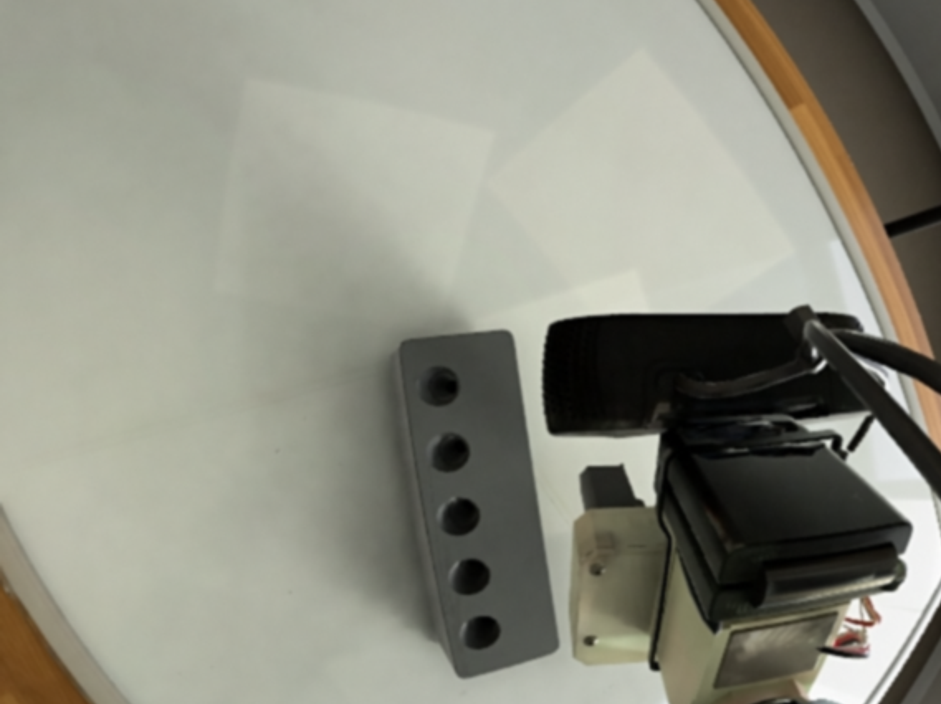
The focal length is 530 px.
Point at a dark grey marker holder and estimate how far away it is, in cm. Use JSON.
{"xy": [465, 420], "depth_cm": 20.4}
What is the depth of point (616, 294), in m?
0.278
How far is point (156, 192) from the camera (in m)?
0.197
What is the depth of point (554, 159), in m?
0.277
